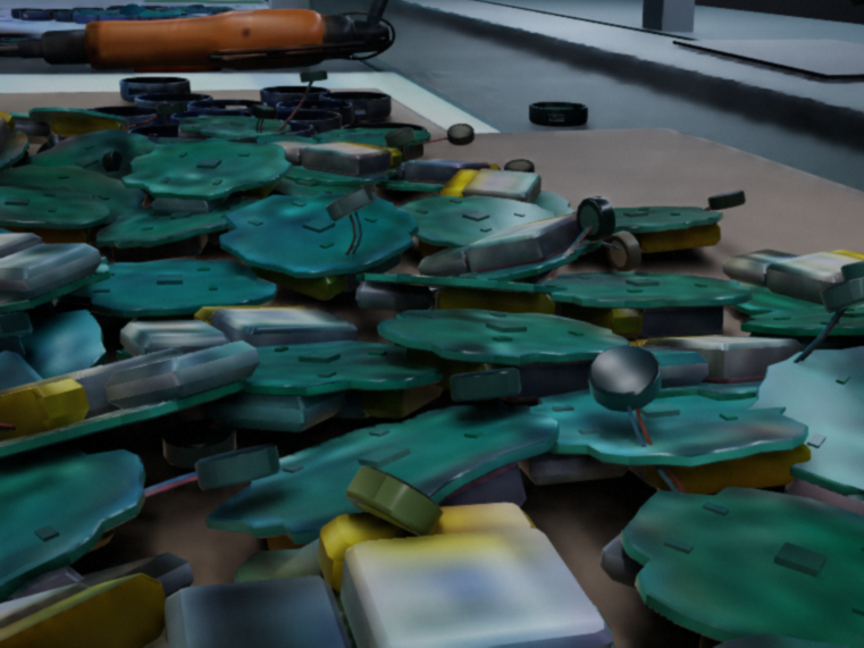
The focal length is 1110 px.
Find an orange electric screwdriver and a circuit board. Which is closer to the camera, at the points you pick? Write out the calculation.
Orange electric screwdriver: at (189, 41), depth: about 70.7 cm
Circuit board: at (194, 191), depth: about 17.1 cm
Depths: 17.1 < 70.7
Answer: circuit board
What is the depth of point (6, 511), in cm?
7.9
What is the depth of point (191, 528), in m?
0.092
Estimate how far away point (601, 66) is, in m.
0.876
